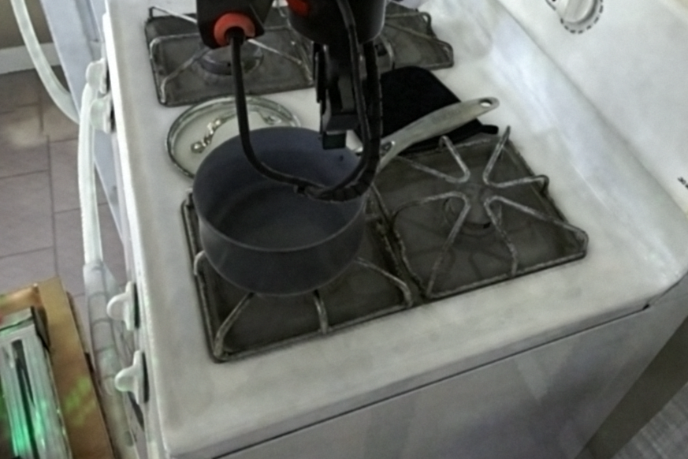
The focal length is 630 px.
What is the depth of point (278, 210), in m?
0.691
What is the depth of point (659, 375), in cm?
113.7
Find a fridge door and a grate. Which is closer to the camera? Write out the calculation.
Fridge door: at (80, 48), depth ≈ 107.0 cm
Grate: at (217, 345), depth ≈ 58.7 cm
Comparison: 58.7 < 107.0
Closer to the camera: grate
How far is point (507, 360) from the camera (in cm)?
68.2
